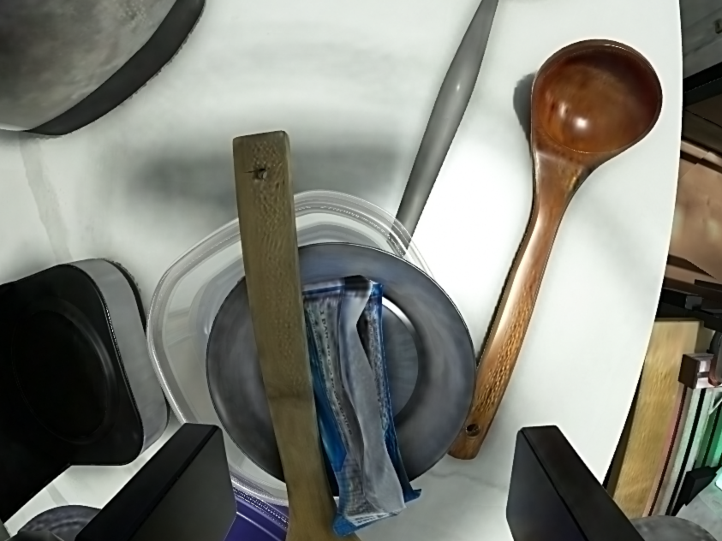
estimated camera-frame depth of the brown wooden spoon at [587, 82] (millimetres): 212
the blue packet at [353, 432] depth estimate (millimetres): 191
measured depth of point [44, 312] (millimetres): 231
